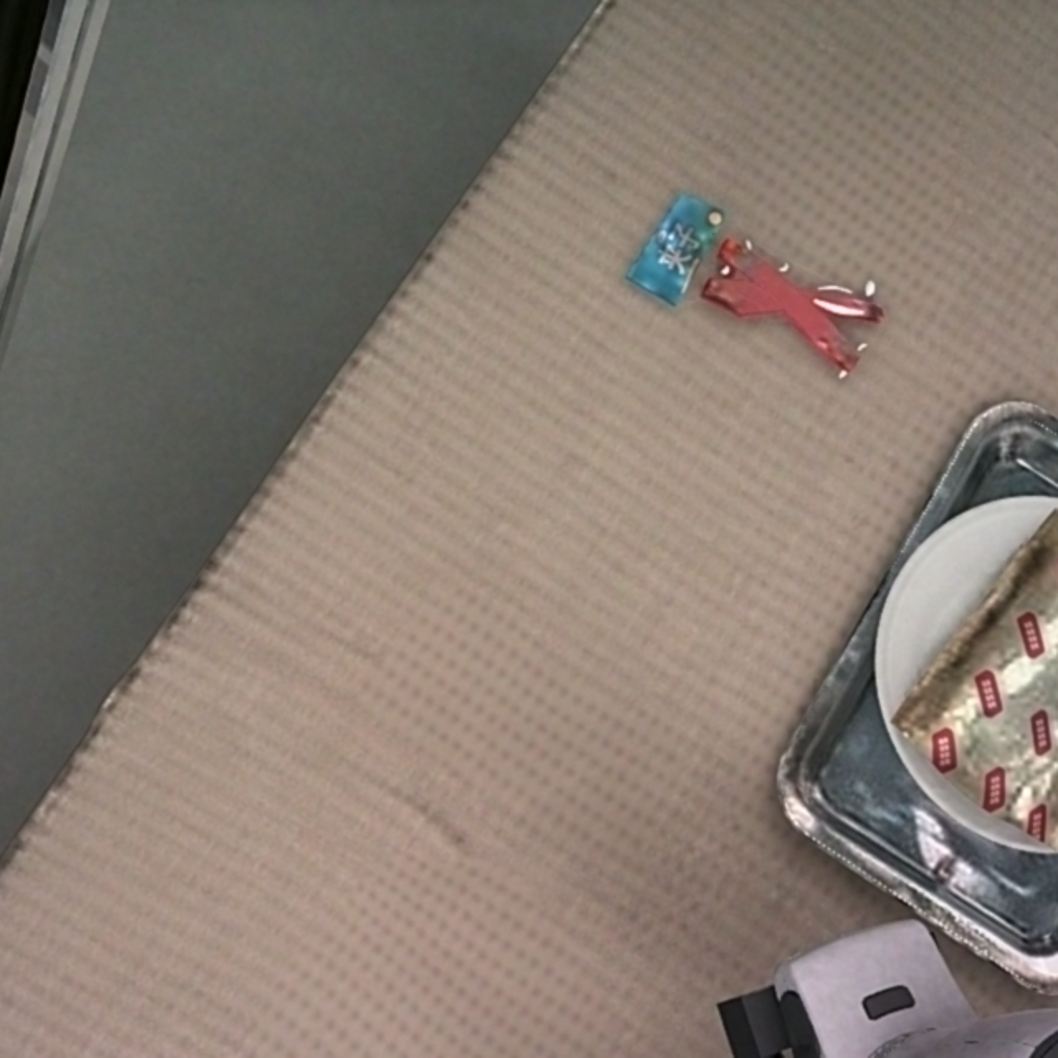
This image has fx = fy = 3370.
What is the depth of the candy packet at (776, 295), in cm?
175.3
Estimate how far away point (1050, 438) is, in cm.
175.2
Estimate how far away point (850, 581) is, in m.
1.73
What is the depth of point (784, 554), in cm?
172.4
